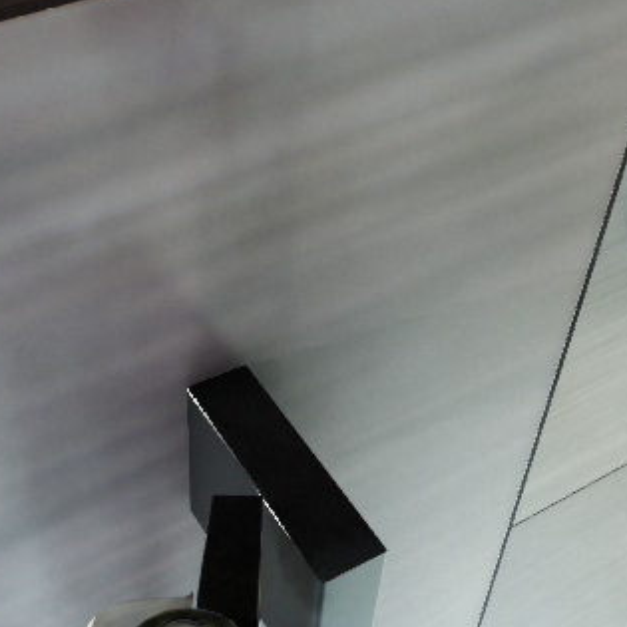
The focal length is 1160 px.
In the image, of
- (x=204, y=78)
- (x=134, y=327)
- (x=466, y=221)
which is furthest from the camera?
(x=466, y=221)

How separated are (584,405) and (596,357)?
5.7cm

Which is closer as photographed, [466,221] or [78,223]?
[78,223]

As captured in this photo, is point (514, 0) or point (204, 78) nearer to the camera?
point (204, 78)

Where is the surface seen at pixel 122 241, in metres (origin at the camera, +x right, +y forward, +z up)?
(-0.026, 0.155, 0.010)

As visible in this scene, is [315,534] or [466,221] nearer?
[315,534]

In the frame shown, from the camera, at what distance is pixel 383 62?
6.38 inches

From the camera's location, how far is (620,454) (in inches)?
39.69

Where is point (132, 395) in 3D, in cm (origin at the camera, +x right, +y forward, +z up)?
(-2.8, 17.7, -1.2)

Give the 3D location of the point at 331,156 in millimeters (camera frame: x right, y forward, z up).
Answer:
(3, 168, 23)

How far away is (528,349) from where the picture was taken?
24.0 cm

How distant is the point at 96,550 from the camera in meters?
0.198

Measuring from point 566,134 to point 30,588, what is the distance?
11.9 centimetres

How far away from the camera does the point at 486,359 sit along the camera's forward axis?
0.233m

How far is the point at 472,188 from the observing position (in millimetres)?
193

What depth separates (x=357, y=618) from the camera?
0.570 feet

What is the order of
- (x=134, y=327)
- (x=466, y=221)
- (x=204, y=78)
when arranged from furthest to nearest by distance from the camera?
(x=466, y=221) → (x=134, y=327) → (x=204, y=78)

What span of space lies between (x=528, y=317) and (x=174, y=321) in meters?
0.087

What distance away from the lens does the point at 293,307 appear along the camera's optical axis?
0.610 feet

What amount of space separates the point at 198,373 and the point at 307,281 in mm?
23

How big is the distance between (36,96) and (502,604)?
3.338ft

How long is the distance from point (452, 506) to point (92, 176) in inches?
5.92

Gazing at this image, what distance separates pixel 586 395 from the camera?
889 millimetres
